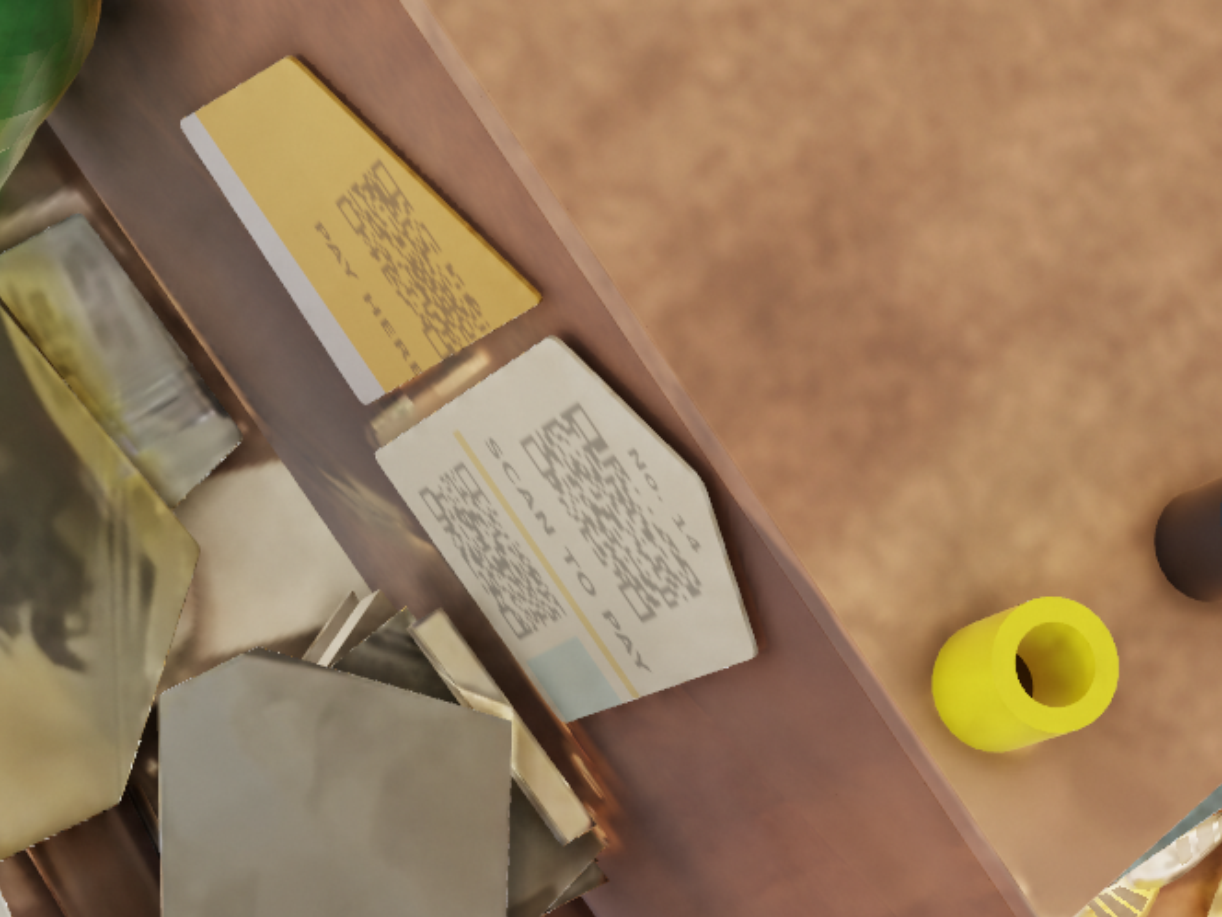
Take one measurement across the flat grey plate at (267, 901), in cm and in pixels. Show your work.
Real span ≈ 11.3 cm
Edge pixels: (160, 847), (507, 847)
Apparent span = 507 − 160 = 347 px
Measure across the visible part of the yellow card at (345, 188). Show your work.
Real span ≈ 10.1 cm
Edge pixels: (266, 68), (453, 353)
Apparent span = √((453 − 266)² + (353 − 68)²) = 341 px
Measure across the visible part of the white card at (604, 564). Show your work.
Real span ≈ 11.0 cm
Edge pixels: (477, 383), (686, 681)
Apparent span = √((686 − 477)² + (681 − 383)²) = 364 px
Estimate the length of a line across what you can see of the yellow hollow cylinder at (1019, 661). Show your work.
Real span ≈ 3.7 cm
Edge pixels: (1000, 613), (1050, 738)
Apparent span = √((1050 − 1000)² + (738 − 613)²) = 135 px
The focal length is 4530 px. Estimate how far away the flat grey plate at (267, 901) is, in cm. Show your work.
Depth = focal length × real span ÷ apparent span = 4530 × 11.3 ÷ 347 = 147.5 cm
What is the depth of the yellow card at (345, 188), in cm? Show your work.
Depth = focal length × real span ÷ apparent span = 4530 × 10.1 ÷ 341 = 134.2 cm
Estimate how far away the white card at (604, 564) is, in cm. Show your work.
Depth = focal length × real span ÷ apparent span = 4530 × 11.0 ÷ 364 = 136.9 cm
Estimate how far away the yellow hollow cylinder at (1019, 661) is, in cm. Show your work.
Depth = focal length × real span ÷ apparent span = 4530 × 3.7 ÷ 135 = 124.2 cm
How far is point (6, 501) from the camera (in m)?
1.534
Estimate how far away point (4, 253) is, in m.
1.562
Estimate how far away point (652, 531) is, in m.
1.336
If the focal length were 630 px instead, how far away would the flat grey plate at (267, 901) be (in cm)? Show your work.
Depth = focal length × real span ÷ apparent span = 630 × 11.3 ÷ 347 = 20.5 cm
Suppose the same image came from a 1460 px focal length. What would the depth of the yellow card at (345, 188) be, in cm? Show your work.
Depth = focal length × real span ÷ apparent span = 1460 × 10.1 ÷ 341 = 43.2 cm
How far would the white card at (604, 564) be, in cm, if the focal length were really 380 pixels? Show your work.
Depth = focal length × real span ÷ apparent span = 380 × 11.0 ÷ 364 = 11.5 cm
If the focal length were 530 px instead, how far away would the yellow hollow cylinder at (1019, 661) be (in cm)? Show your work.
Depth = focal length × real span ÷ apparent span = 530 × 3.7 ÷ 135 = 14.5 cm
